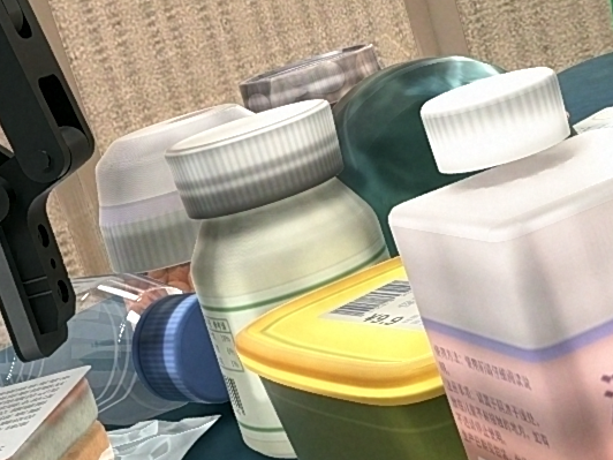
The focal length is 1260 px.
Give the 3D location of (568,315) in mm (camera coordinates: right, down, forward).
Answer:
(47, 15, 222)

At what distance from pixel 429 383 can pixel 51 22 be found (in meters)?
1.18

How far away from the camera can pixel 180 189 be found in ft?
1.26

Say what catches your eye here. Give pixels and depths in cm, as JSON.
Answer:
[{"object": "mouthwash bottle", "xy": [580, 255], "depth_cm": 22.2}]

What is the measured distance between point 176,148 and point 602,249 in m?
0.19

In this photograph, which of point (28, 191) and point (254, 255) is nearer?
point (28, 191)

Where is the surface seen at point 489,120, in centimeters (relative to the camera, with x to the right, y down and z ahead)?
(3.6, -2.1, 24.5)

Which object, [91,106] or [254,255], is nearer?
[254,255]

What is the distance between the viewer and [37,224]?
338 millimetres

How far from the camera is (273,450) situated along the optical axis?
0.39 m

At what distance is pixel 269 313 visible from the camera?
36.0 cm

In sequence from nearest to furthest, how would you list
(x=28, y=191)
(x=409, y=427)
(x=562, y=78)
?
(x=409, y=427)
(x=28, y=191)
(x=562, y=78)

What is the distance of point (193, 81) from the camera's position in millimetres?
1480

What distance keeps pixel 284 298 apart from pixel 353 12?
126.4 centimetres

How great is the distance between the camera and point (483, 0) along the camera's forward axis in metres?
1.61

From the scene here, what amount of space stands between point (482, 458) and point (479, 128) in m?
0.07

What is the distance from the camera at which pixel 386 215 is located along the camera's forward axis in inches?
16.14

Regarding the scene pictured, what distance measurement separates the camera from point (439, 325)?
0.844ft
